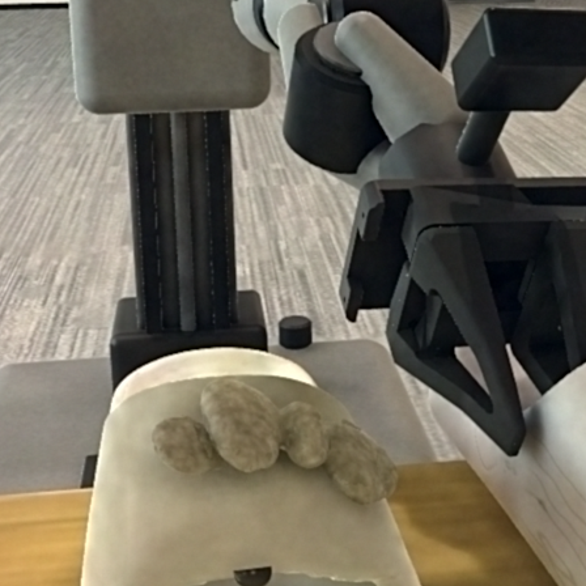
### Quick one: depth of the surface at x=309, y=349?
approximately 1356 mm

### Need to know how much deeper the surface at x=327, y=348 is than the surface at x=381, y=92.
approximately 872 mm

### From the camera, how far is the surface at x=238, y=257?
approximately 2362 mm

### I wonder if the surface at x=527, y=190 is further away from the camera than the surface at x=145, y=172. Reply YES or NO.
NO

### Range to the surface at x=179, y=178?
approximately 1134 mm

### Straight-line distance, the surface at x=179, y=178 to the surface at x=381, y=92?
approximately 665 mm

